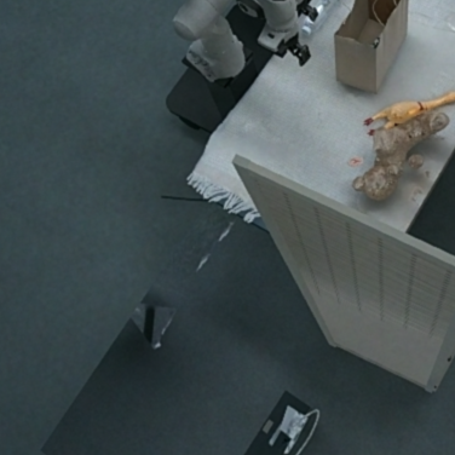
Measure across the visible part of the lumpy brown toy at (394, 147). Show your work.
Real span: about 32.9 cm
Edges: (360, 191), (423, 111)
Apparent span = sqrt((423 - 360)^2 + (191 - 111)^2) = 102 px
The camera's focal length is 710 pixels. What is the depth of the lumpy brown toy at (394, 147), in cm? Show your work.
Distance = focal length * real span / apparent span = 710 * 32.9 / 102 = 229.0 cm
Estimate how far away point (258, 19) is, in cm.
334.1
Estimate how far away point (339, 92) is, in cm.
246.5
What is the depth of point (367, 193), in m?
2.207
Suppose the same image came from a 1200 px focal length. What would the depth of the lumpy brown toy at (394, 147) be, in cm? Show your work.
Distance = focal length * real span / apparent span = 1200 * 32.9 / 102 = 387.1 cm
